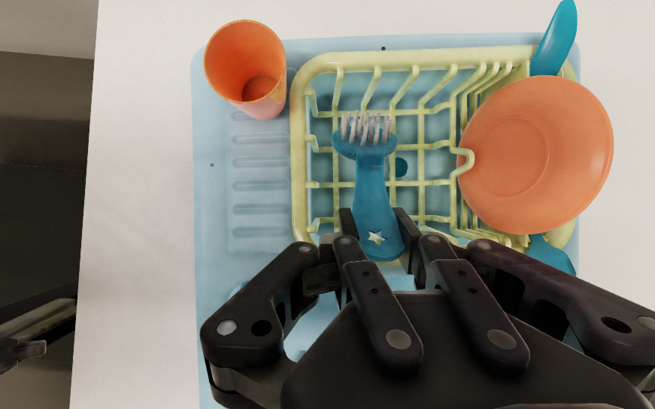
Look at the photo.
Between the surface at x=140, y=242 and the blue brush @ x=369, y=152, the object deeper in the scene is the surface at x=140, y=242.
Looking at the surface at x=638, y=331 and the orange cup @ x=236, y=64, the one further back is the orange cup @ x=236, y=64.
The distance from the camera to the blue utensil @ x=560, y=37 is 7.0 in.
The distance from the camera to the orange plate @ x=519, y=167 is 7.2 in.
The camera is separated from the surface at x=308, y=13 by 11.3 in.
From the blue utensil @ x=560, y=37 to the orange plate @ x=519, y=167 it is 3.1 in.
Straight-line distance, the blue brush @ x=369, y=152 to the surface at x=140, y=242: 10.5 in.
By my estimate, the yellow dish drying rack @ x=319, y=65 is 7.2 in from the camera.
